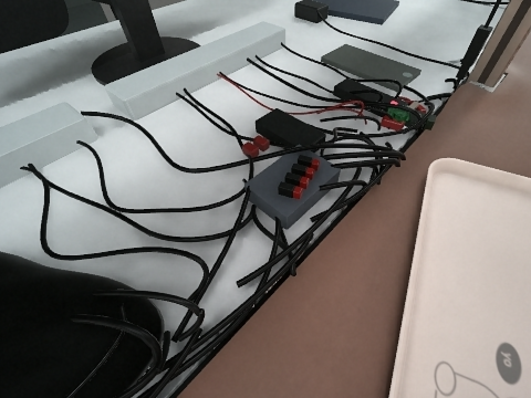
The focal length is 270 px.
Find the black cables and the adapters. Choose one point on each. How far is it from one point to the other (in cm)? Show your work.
Black cables: pixel (252, 299), depth ≈ 21.7 cm
Adapters: pixel (302, 9), depth ≈ 63.0 cm
Offset in the image plane ≈ 52.2 cm
Depth offset = 63.0 - 21.7 = 41.3 cm
Distance = √(offset in the image plane² + depth offset²) = √(52.2² + 41.3²) = 66.6 cm
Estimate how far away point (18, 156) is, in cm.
31.2
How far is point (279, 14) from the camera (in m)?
0.671
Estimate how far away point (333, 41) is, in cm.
57.1
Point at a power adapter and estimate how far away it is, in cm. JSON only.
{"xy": [272, 122], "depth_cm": 36.3}
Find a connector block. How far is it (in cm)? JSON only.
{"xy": [292, 188], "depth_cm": 26.5}
